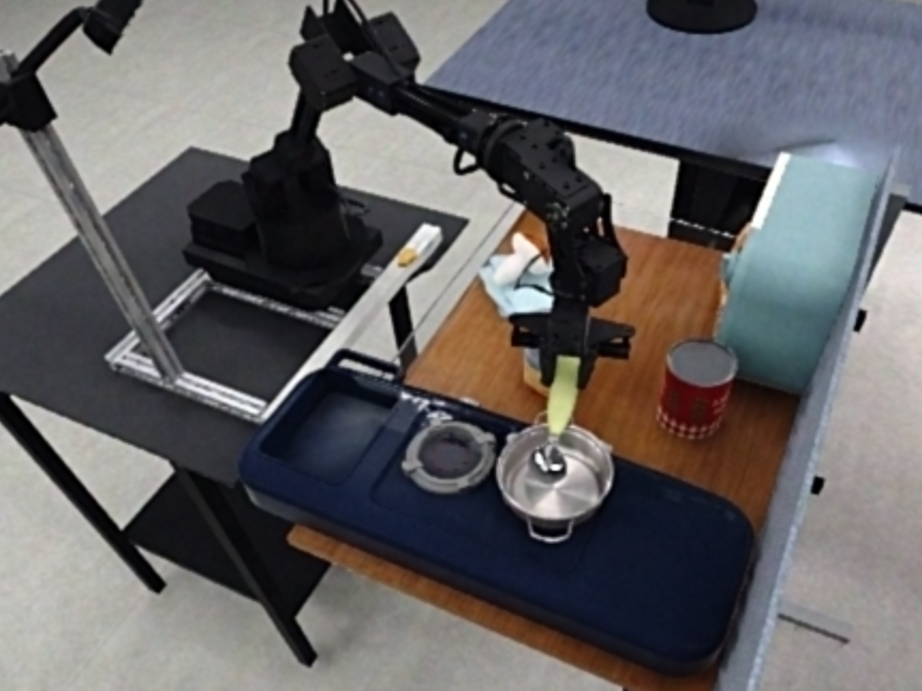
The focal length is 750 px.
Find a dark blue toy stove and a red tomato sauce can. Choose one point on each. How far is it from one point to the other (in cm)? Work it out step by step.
Dark blue toy stove: pixel (356, 484), depth ≈ 69.7 cm
Red tomato sauce can: pixel (687, 394), depth ≈ 72.2 cm
Gap in the image plane ≈ 32.6 cm
Depth gap = 72.2 - 69.7 = 2.5 cm
Total distance = √(gap in the image plane² + depth gap²) = √(32.6² + 2.5²) = 32.7 cm
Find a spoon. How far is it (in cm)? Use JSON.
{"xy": [561, 407], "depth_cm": 62.6}
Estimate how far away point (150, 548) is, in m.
1.319
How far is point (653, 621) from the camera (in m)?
0.604
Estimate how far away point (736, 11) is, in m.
1.348
